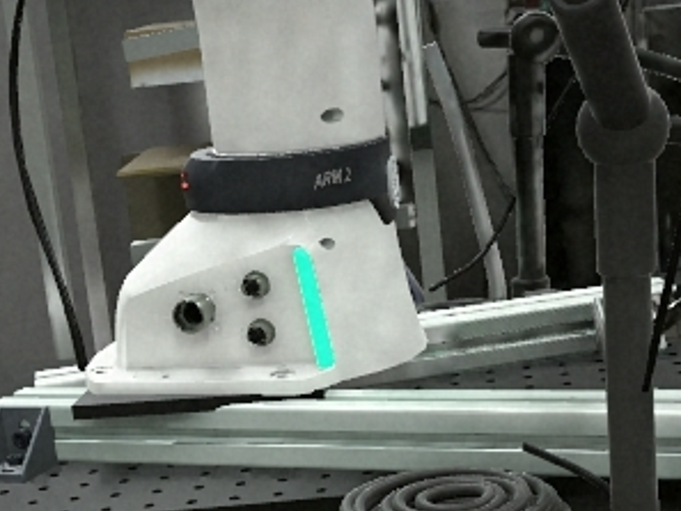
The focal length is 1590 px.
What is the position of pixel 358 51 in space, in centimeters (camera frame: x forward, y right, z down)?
(97.1, 1.1, -12.3)

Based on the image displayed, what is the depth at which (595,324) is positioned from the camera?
114.5 centimetres

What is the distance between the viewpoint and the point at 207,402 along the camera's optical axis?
0.96 metres

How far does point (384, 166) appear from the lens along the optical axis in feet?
3.26

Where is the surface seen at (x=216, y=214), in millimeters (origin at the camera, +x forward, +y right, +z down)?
(988, -77, -25)

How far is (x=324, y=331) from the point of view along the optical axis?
963 mm

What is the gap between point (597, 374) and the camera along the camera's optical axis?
1.08 metres

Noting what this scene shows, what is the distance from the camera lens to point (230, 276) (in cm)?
97.6

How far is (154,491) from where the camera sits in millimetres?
946

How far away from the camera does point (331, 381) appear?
96.3 cm

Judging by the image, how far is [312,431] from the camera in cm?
95.2
